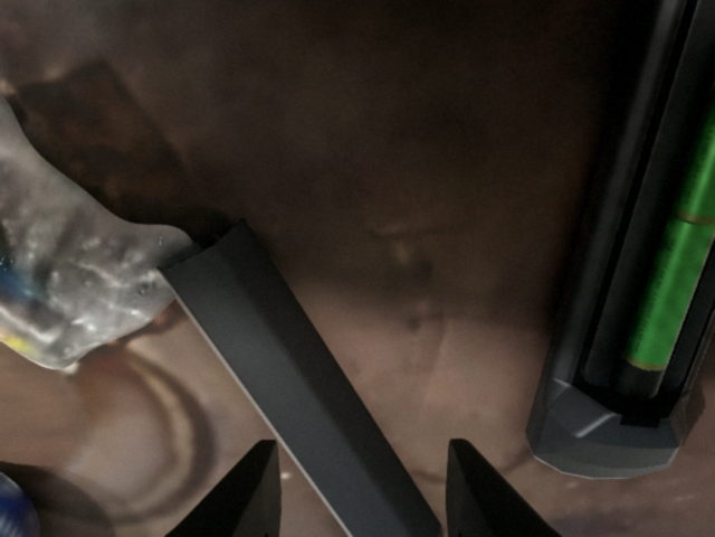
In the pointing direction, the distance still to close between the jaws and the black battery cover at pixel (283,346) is 4 inches.
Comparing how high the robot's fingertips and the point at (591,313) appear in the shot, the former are lower.
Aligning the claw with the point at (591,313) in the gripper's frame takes 3 inches right and 1 inch down.
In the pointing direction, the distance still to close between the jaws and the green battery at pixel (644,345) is 3 inches.
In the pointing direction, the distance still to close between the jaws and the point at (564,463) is 4 inches.
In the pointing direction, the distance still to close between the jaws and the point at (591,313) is 4 inches.
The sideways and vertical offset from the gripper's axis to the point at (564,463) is 3 inches right and 3 inches down.
